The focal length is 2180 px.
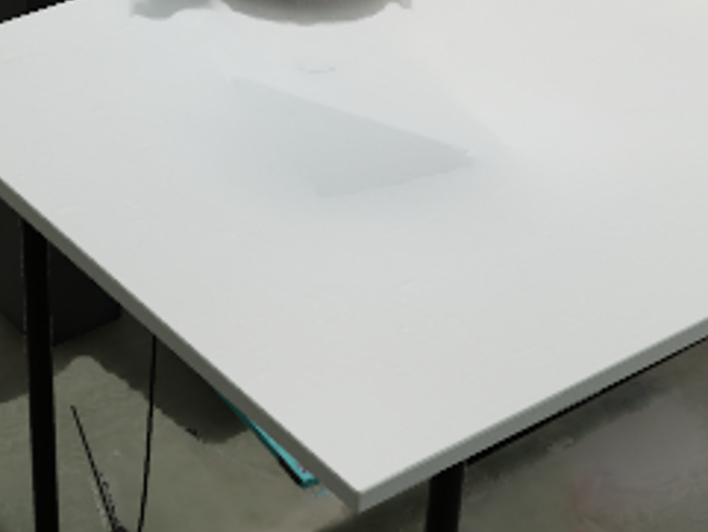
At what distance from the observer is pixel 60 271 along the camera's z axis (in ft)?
9.994

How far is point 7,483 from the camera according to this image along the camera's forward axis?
288.0 centimetres

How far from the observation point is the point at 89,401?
119.08 inches

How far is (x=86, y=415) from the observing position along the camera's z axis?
299.9 centimetres

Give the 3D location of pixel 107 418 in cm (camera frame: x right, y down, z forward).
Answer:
(-34.1, 21.1, 299.7)

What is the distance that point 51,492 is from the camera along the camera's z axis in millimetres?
2635

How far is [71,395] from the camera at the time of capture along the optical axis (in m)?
3.033

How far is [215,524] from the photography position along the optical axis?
2.840 metres

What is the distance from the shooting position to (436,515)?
1.904 meters

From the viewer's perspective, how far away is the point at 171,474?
9.556 ft
